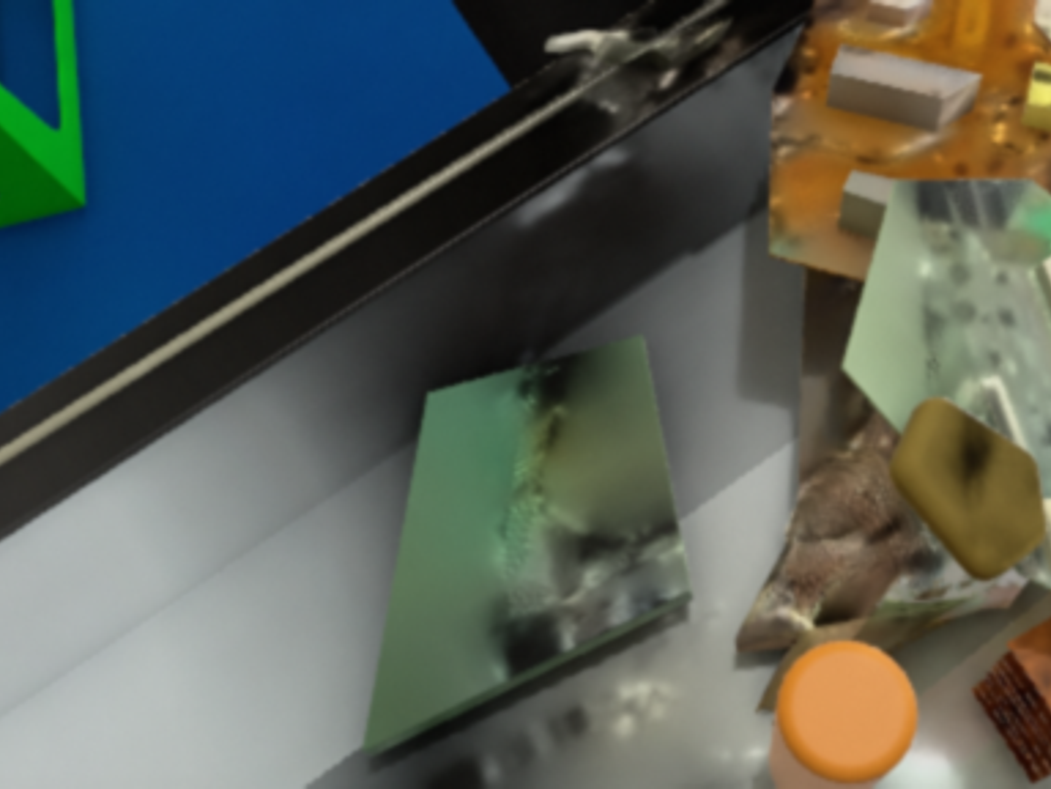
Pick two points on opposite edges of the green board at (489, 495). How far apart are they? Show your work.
True size: about 12.7 cm
Edges: (459, 383), (538, 676)
Size in the image = sqrt((538 - 459)^2 + (676 - 383)^2) = 303 px
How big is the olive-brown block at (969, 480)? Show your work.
True size: about 5.4 cm
Edges: (912, 411), (1030, 553)
Size in the image = sqrt((1030 - 912)^2 + (553 - 411)^2) = 185 px
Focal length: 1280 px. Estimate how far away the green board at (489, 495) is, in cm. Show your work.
Depth = focal length * true size / size in the image = 1280 * 12.7 / 303 = 53.7 cm
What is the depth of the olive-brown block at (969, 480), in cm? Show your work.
Depth = focal length * true size / size in the image = 1280 * 5.4 / 185 = 37.4 cm
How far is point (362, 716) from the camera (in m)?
0.52
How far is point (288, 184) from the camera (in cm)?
109.4
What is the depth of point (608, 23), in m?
1.14
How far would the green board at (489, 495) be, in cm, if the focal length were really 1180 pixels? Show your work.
Depth = focal length * true size / size in the image = 1180 * 12.7 / 303 = 49.5 cm
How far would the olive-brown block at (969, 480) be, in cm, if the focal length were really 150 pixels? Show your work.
Depth = focal length * true size / size in the image = 150 * 5.4 / 185 = 4.4 cm
